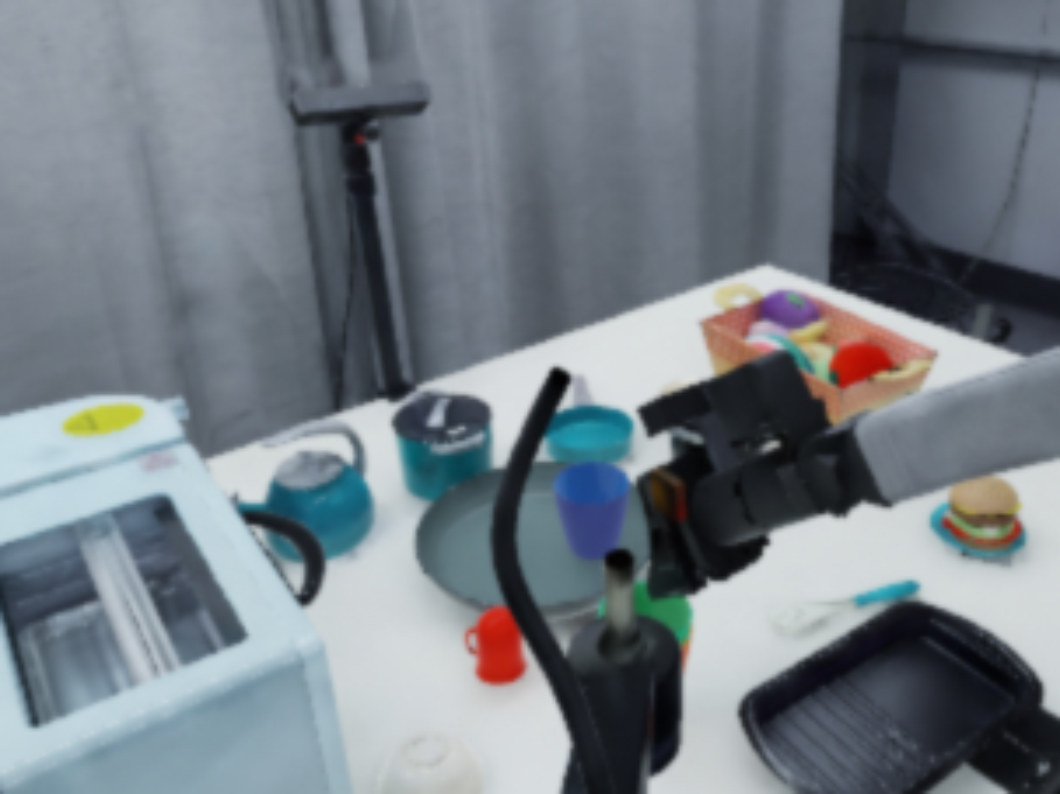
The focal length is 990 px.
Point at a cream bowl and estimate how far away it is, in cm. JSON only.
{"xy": [418, 792], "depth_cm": 73.3}
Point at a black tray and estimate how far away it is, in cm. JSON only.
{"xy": [935, 662], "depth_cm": 88.3}
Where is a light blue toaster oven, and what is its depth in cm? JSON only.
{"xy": [246, 764], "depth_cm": 62.4}
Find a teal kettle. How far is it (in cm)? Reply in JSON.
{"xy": [351, 515], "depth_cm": 102.8}
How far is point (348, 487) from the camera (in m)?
1.033
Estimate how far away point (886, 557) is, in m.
1.022
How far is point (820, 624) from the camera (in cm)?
93.3
